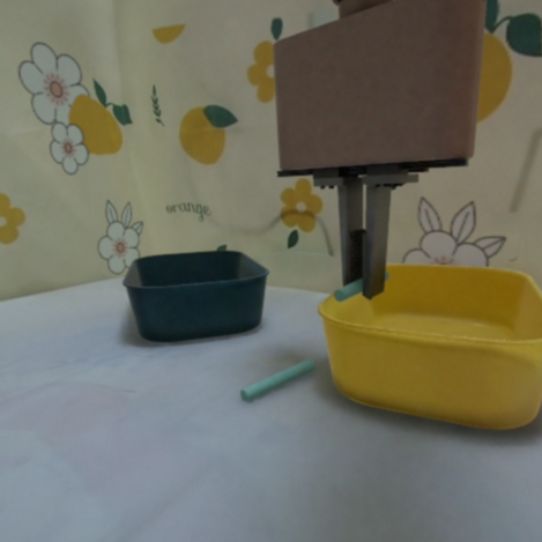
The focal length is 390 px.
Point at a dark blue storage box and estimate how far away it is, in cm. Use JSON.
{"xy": [161, 310], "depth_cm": 40.2}
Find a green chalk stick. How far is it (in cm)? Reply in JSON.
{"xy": [305, 365], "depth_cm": 33.2}
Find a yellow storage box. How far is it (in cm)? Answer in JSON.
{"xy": [461, 323], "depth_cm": 44.2}
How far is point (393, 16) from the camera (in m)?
0.240
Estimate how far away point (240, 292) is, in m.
0.419
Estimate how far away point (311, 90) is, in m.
0.287
